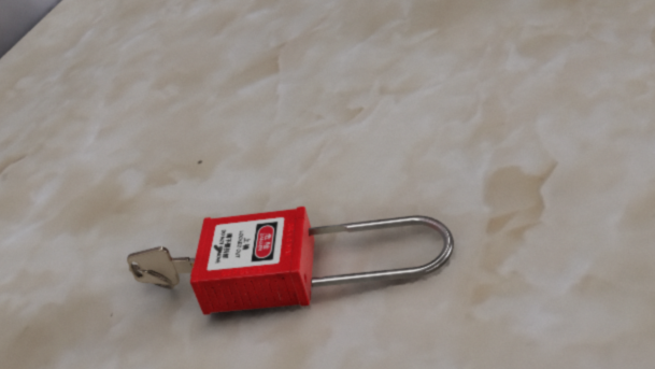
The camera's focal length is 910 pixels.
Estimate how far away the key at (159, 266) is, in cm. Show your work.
Real size ~ 2.7 cm
Edges: (126, 258), (187, 273)
Apparent size = sqrt((187 - 126)**2 + (273 - 258)**2) = 63 px
Distance = focal length * real size / apparent size = 910 * 2.7 / 63 = 39.0 cm
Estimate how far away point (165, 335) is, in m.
0.383
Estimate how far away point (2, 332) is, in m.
0.425
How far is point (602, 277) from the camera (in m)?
0.323
